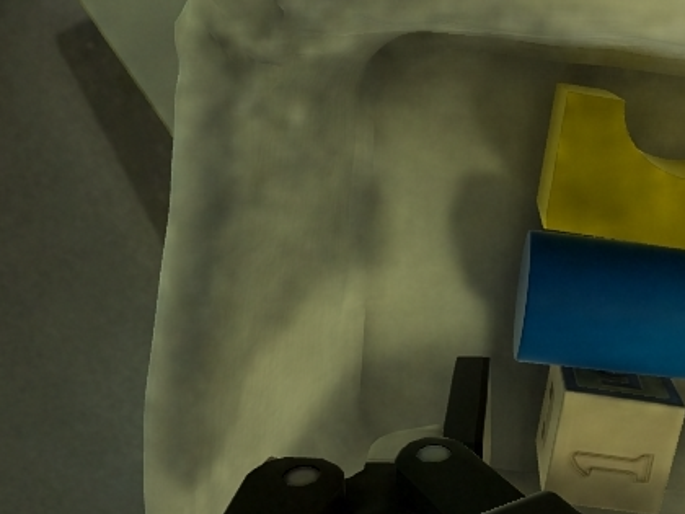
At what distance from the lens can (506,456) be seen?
0.695 ft

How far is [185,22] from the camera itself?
0.376 ft

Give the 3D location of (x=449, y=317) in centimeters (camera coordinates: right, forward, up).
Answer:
(2.9, 20.5, -1.6)

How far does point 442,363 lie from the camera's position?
8.21 inches

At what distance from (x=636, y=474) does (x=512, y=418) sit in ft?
0.137

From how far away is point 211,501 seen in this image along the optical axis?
0.477ft

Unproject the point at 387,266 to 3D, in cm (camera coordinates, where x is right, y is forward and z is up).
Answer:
(1.2, 20.3, -0.3)

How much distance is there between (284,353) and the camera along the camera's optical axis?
0.567 ft

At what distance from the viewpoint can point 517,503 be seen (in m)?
0.095

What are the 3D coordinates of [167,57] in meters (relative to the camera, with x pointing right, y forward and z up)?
(-0.040, 0.208, 0.048)

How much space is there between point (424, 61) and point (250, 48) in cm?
8.2

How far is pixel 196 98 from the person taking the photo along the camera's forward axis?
11.7 cm

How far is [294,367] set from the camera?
179 mm

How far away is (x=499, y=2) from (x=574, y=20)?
0.42 inches

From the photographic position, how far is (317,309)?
0.185 meters
